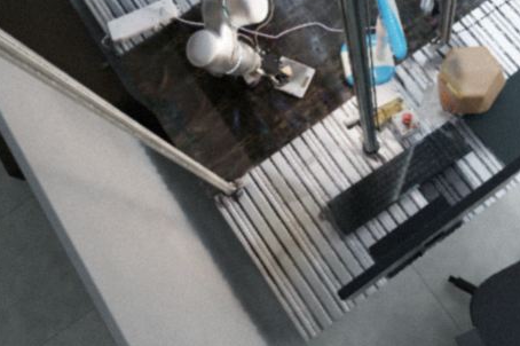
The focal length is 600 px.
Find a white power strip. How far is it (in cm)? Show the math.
Pixel: (130, 26)
Endpoints: (110, 34), (178, 5)
Apparent span = √((178 − 110)² + (34 − 5)²) = 74 px
True span ≈ 25.0 cm
Depth = focal length × true span / apparent span = 600 × 25.0 / 74 = 202.7 cm
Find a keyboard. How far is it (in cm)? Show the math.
Pixel: (359, 199)
Endpoints: (335, 219), (460, 136)
Apparent span = √((460 − 335)² + (219 − 136)²) = 150 px
True span ≈ 45.6 cm
Depth = focal length × true span / apparent span = 600 × 45.6 / 150 = 182.4 cm
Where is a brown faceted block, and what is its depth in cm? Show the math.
Pixel: (471, 78)
Endpoints: (471, 47), (471, 113)
Apparent span = 113 − 47 = 66 px
True span ≈ 20.0 cm
Depth = focal length × true span / apparent span = 600 × 20.0 / 66 = 181.8 cm
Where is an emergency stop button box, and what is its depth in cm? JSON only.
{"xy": [408, 122], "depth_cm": 176.8}
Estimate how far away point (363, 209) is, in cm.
179.4
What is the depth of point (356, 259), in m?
1.787
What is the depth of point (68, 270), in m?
2.630
